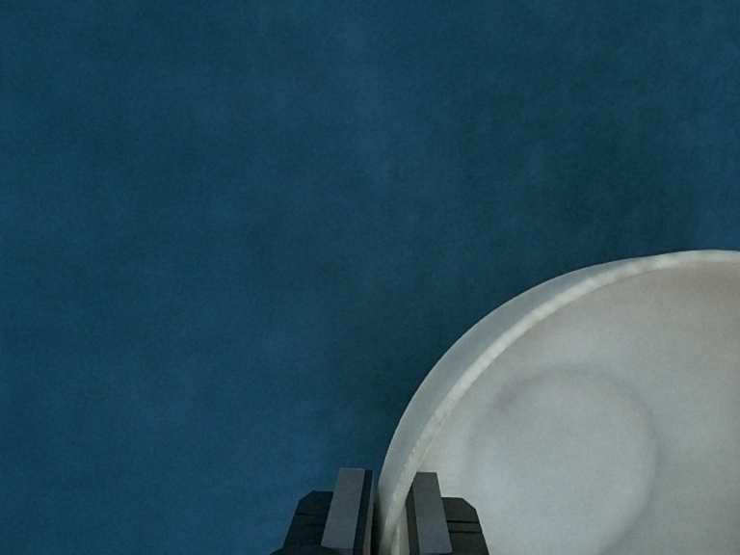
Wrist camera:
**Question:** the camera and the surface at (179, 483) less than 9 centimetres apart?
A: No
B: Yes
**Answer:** A: No

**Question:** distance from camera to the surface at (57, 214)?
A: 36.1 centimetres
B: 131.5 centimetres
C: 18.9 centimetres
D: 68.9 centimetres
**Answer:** C: 18.9 centimetres

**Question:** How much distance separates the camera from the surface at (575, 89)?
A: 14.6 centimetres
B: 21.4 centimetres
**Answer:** B: 21.4 centimetres

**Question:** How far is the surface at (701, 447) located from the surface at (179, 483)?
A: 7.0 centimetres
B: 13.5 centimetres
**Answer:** B: 13.5 centimetres

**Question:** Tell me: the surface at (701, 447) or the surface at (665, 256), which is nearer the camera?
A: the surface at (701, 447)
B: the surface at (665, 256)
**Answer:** B: the surface at (665, 256)

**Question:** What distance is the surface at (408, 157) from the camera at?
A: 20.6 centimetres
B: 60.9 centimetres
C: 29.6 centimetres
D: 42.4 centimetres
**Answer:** A: 20.6 centimetres

